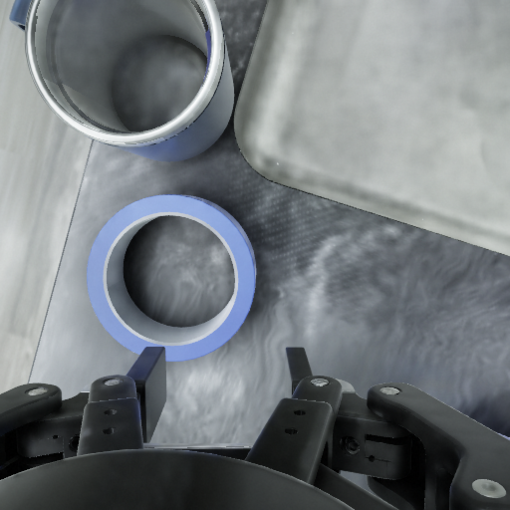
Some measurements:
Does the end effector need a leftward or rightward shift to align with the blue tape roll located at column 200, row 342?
left
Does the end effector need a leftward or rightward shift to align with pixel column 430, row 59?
right
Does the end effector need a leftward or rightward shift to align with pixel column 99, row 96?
left
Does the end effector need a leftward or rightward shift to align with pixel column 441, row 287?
right
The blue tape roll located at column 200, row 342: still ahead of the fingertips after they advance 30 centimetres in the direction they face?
No
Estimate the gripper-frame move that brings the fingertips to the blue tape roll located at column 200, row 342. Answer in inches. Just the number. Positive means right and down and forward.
-0.9, 0.9, 4.9
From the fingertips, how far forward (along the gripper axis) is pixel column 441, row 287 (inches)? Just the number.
6.2
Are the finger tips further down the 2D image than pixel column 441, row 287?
Yes
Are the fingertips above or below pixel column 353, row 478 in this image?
Above
